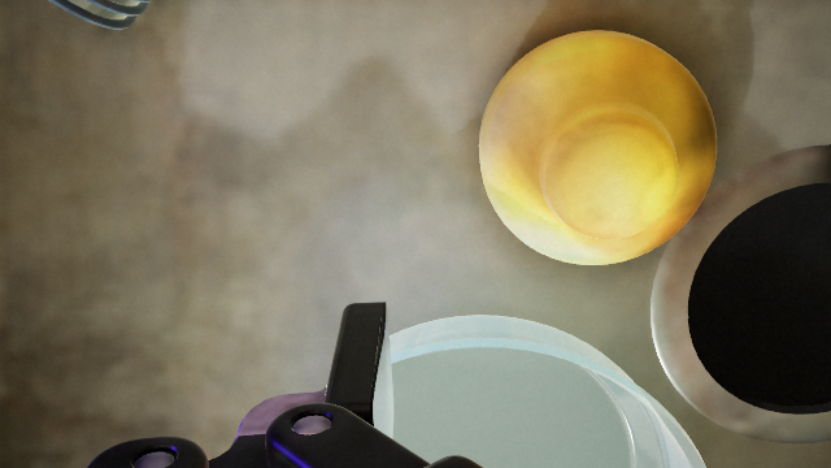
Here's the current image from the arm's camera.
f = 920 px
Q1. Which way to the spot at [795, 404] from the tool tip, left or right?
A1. right

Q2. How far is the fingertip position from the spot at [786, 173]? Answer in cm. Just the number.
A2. 14.0

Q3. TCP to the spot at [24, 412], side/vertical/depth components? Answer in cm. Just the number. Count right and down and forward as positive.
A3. (-18.0, +9.6, +11.9)

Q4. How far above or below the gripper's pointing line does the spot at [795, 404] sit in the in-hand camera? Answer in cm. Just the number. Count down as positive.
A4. +9.2

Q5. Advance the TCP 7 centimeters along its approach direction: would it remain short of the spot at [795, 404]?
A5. Yes.

